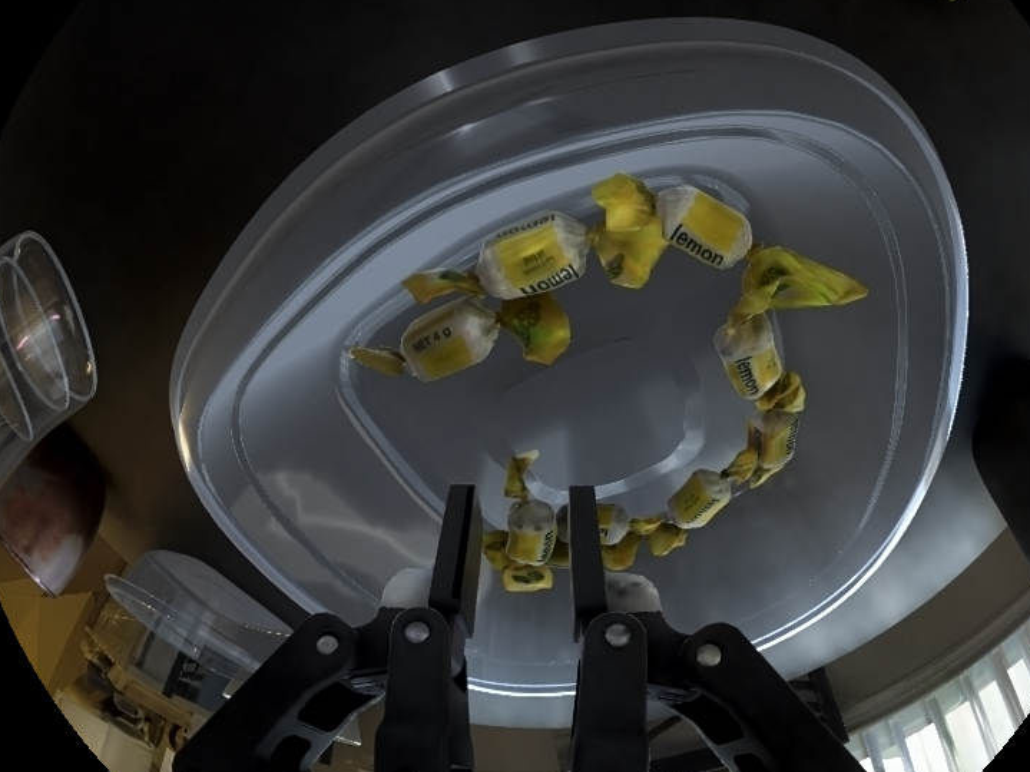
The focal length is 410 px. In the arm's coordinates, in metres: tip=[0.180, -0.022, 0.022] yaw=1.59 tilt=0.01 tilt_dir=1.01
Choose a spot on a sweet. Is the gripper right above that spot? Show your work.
Sweet: at (526, 517)
Where the gripper would land: (526, 454)
Error right in the picture ≈ 0.000 m
Error up in the picture ≈ -0.017 m
Picture right, in the arm's axes = (cos(yaw), sin(yaw)) = (cos(1.59), sin(1.59)) = (-0.019, 1.000)
Picture up, in the arm's axes = (-sin(yaw), cos(yaw)) = (-1.000, -0.019)
Move = error right × picture right + error up × picture up = 0.000 × (-0.019, 1.000) + (-0.017) × (-1.000, -0.019) = (0.017, 0.000) m
New position = tip + move = (0.180, -0.022) + (0.017, 0.000) = (0.197, -0.022) m
Distance to move = √(0.017² + 0.000²) = 0.017 m
Lined up (within 0.02 m)? 0.017 < 0.02, so yes
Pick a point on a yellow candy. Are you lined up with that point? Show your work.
Yellow candy: at (536, 321)
Where the gripper would land: (526, 454)
Error right in the picture ≈ 0.004 m
Error up in the picture ≈ 0.052 m
Picture right, in the arm's axes = (cos(yaw), sin(yaw)) = (cos(1.59), sin(1.59)) = (-0.019, 1.000)
Picture up, in the arm's axes = (-sin(yaw), cos(yaw)) = (-1.000, -0.019)
Move = error right × picture right + error up × picture up = 0.004 × (-0.019, 1.000) + 0.052 × (-1.000, -0.019) = (-0.052, 0.003) m
New position = tip + move = (0.180, -0.022) + (-0.052, 0.003) = (0.128, -0.019) m
Distance to move = √((-0.052)² + 0.003²) = 0.052 m
Lined up (within 0.02 m)? 0.052 ≥ 0.02, so no
